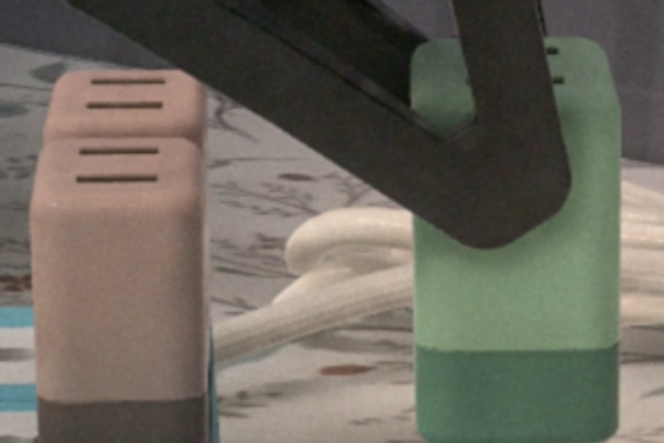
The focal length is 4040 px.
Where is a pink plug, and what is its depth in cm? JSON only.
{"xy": [129, 396], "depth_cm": 61.7}
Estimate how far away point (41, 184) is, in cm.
61.6
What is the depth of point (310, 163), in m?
0.947
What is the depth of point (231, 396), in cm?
77.2
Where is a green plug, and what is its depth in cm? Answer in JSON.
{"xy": [479, 328], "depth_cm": 50.8}
